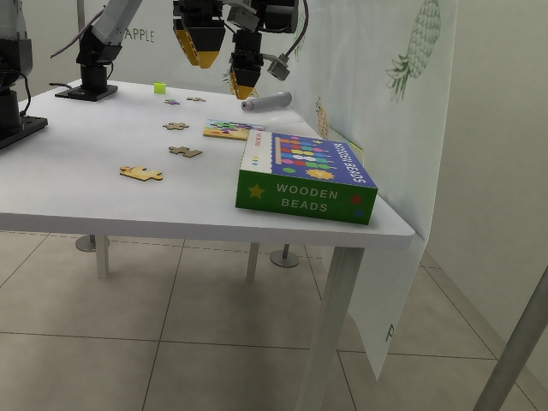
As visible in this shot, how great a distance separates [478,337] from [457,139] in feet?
3.150

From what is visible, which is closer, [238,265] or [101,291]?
[101,291]

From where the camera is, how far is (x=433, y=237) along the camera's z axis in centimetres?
206.0

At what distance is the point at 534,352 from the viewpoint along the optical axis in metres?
1.367

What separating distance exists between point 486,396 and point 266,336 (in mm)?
966

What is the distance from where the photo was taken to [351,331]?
1.420 meters

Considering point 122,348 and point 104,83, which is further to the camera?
point 122,348

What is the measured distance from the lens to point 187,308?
54.95 inches

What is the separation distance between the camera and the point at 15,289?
134.6 cm

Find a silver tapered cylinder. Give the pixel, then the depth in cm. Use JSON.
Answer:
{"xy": [264, 102], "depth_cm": 115.0}

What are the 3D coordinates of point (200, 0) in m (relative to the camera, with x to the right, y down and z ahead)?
(-0.108, -0.302, 0.559)

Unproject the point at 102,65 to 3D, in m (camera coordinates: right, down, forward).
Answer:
(-0.453, -0.369, 0.994)

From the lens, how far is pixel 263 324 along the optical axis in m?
1.384

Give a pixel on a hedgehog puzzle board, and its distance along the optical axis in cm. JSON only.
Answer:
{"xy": [238, 131], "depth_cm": 86.5}

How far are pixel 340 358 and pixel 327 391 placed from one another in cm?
15.4

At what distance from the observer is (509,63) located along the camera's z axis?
5.358 feet

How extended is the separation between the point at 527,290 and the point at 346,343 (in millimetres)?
700

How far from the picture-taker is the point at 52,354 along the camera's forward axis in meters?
1.124

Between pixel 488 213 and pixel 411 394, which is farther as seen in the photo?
pixel 488 213
